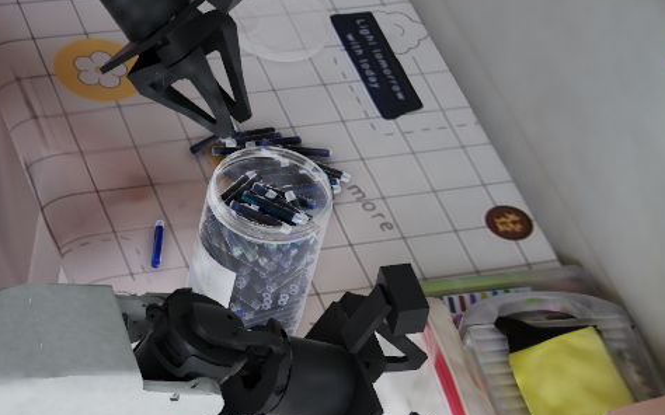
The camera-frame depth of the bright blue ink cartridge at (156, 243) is 6.9 feet.
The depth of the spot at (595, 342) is 6.7 feet.
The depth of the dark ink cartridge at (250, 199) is 6.5 feet.
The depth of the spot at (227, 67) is 6.4 feet.
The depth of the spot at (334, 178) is 7.2 feet.
